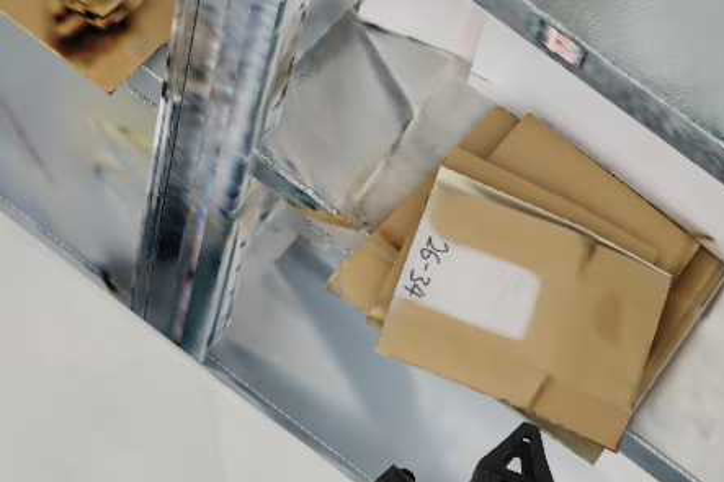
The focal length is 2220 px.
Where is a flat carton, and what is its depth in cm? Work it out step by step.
Location: (538, 319)
Endpoints: (407, 258), (647, 360)
Apparent size = sqrt((647 - 407)^2 + (360 - 258)^2) = 261 px
True size: about 22.4 cm
Depth = focal length * true size / apparent size = 2220 * 22.4 / 261 = 190.5 cm
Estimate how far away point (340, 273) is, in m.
1.92
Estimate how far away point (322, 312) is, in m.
2.37
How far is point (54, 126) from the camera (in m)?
2.40
